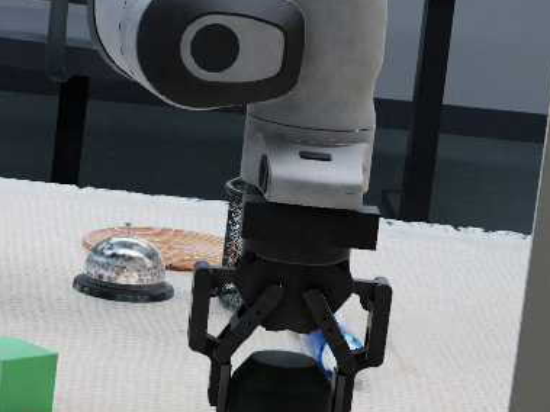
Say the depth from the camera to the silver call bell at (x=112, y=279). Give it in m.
2.46
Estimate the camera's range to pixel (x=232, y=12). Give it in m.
1.92
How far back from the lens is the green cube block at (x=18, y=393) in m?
2.05
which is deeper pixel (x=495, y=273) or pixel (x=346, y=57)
pixel (x=495, y=273)
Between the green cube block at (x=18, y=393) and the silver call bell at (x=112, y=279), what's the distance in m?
0.42
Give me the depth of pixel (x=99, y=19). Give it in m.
2.03
